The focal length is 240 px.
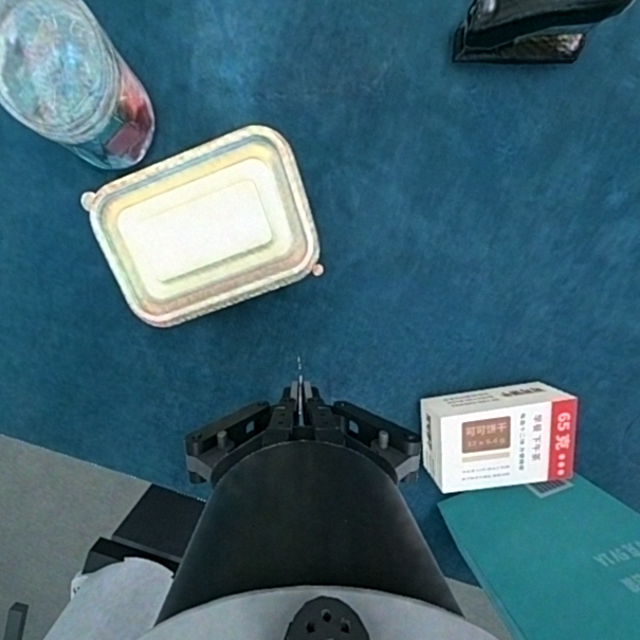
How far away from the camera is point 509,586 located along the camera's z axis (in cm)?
23.4

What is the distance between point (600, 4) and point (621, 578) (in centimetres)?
47.2

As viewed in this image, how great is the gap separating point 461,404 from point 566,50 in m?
0.358

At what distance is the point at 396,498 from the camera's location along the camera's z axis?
0.225 feet

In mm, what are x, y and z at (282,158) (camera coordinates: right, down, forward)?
(-35, -128, 210)

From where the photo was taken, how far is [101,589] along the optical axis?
251mm

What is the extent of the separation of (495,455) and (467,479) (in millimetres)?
42

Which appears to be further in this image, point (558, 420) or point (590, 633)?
point (558, 420)

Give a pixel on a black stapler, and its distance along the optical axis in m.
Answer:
(514, 28), 0.253 m

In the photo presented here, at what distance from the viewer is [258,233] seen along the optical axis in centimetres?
21.4

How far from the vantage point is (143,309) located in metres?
0.209

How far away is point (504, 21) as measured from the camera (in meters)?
0.249

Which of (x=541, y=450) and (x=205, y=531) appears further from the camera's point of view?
(x=541, y=450)

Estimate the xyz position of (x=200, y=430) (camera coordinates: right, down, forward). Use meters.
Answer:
(-0.068, 0.061, 0.121)

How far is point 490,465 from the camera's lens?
11.18 inches

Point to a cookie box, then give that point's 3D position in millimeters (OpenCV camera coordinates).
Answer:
[506,426], at (198, 121, 281)

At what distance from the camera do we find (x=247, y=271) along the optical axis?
0.720 ft

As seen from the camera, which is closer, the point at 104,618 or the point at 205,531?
the point at 205,531

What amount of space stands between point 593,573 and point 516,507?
0.075 metres
